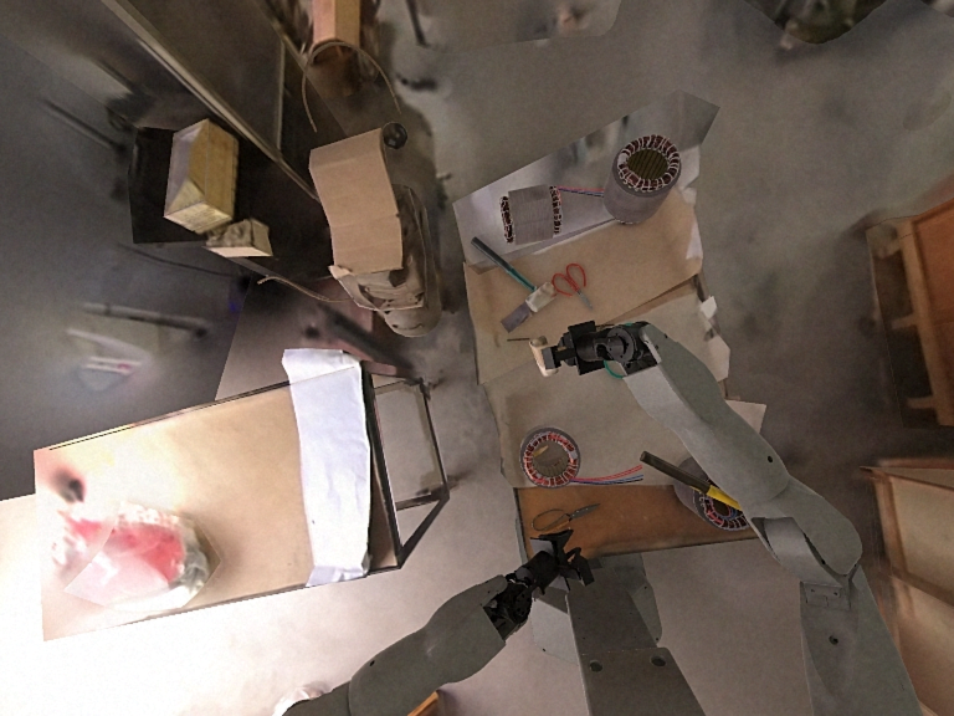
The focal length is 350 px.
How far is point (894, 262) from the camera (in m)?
1.48
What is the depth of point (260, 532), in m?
1.07
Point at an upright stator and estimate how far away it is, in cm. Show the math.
Location: (652, 167)
Edges: (613, 161), (668, 195)
Span in the image = sqrt((668 - 613)^2 + (195 - 161)^2) = 65 px
Physical span ≈ 16.1 cm
Distance = focal length * physical span / span in the image = 350 * 16.1 / 65 = 86.7 cm
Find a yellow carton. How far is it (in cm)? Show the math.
Location: (198, 162)
Edges: (196, 228), (201, 122)
Span in the image = sqrt((201 - 196)^2 + (228 - 122)^2) = 106 px
Physical span ≈ 34.3 cm
Distance = focal length * physical span / span in the image = 350 * 34.3 / 106 = 113.3 cm
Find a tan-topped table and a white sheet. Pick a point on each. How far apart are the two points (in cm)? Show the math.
Tan-topped table: at (209, 453), depth ≈ 112.3 cm
White sheet: at (344, 449), depth ≈ 105.0 cm
Difference across the image ≈ 46.8 cm
Depth difference = 112.3 - 105.0 = 7.3 cm
Straight-line distance = sqrt(difference across the image^2 + depth difference^2) = sqrt(46.8^2 + 7.3^2) = 47.4 cm
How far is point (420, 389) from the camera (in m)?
1.76
